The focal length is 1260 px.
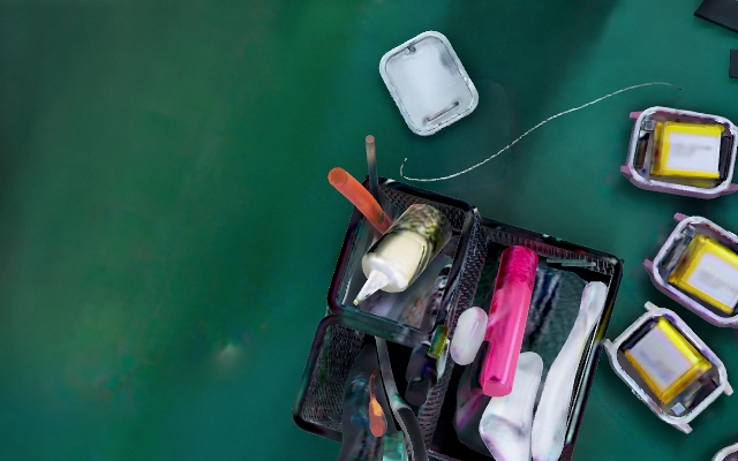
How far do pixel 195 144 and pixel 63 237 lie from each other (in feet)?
0.255

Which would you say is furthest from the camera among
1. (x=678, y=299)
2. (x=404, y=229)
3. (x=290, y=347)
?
(x=290, y=347)

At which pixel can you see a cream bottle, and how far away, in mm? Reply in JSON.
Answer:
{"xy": [426, 236], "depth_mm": 496}

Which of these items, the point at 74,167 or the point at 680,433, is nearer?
the point at 680,433

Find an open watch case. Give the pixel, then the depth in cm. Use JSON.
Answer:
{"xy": [691, 269], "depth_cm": 54.5}

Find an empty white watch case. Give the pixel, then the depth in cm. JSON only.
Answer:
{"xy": [435, 73], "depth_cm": 58.7}

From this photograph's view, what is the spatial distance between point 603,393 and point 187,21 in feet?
0.867

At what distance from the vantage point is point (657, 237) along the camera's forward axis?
0.562 m

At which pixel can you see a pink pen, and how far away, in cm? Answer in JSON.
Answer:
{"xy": [506, 315], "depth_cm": 52.0}

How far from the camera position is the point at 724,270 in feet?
1.780

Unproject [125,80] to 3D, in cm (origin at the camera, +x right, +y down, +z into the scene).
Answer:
(-11.8, -7.3, 61.4)

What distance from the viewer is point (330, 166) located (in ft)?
1.938

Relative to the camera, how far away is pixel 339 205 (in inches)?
23.12

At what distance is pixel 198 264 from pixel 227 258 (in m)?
0.014

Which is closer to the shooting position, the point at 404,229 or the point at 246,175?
the point at 404,229

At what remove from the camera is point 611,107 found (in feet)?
1.881

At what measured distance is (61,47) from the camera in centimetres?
62.2

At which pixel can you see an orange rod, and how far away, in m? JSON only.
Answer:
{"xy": [340, 176], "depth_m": 0.435}

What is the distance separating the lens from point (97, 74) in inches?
24.28

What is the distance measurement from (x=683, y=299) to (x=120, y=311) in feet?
0.847

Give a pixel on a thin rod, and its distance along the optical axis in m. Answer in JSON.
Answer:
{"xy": [373, 151], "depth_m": 0.452}

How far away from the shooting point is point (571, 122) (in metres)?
0.575

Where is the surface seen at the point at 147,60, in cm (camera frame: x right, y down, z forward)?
(-10.8, -8.3, 61.4)
